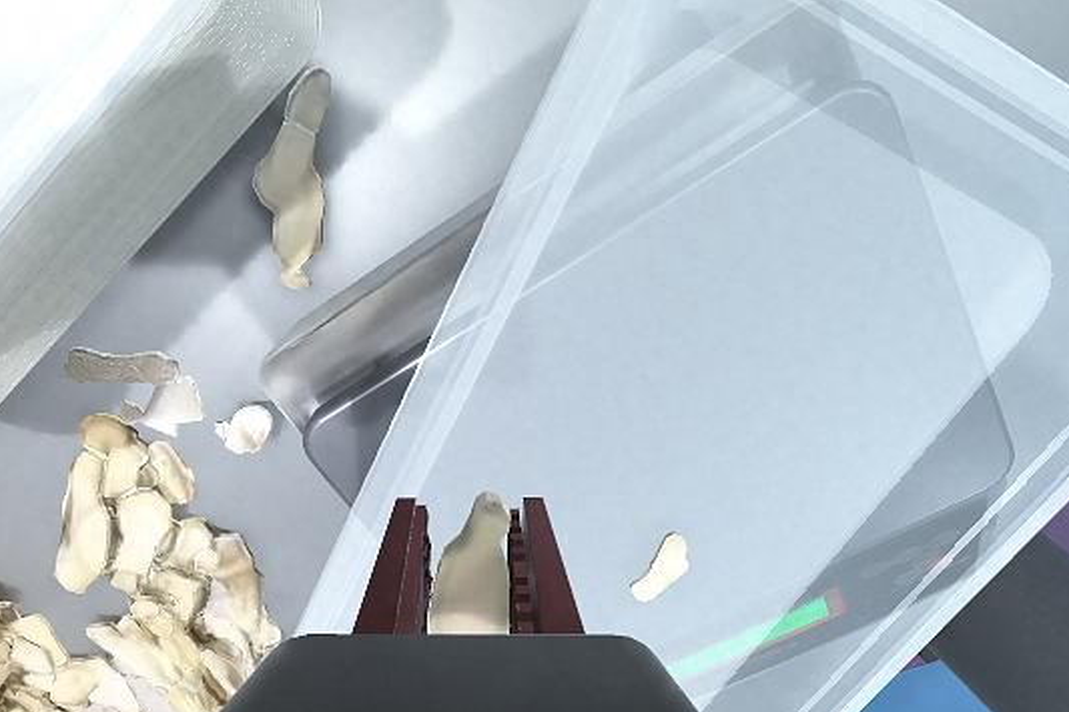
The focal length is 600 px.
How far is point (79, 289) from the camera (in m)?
0.193
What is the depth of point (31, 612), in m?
0.314
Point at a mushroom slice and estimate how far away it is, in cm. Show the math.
Position in the image: (291, 187)
Edges: (284, 284), (294, 86)
Size in the image = sqrt((294 - 284)^2 + (284 - 86)^2) = 198 px
Actual size ≈ 7.3 cm
Depth = focal length * actual size / size in the image = 600 * 7.3 / 198 = 22.1 cm
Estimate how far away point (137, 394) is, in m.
0.267
